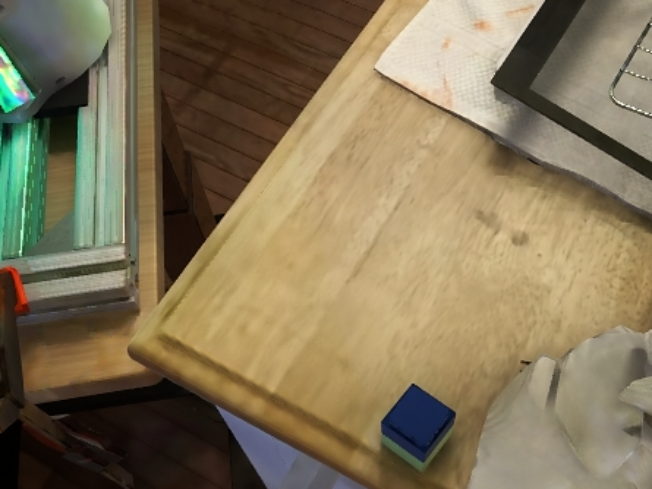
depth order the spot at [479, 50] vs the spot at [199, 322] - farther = The spot at [479, 50]
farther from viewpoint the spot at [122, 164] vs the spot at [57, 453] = The spot at [57, 453]
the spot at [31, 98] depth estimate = 62 centimetres
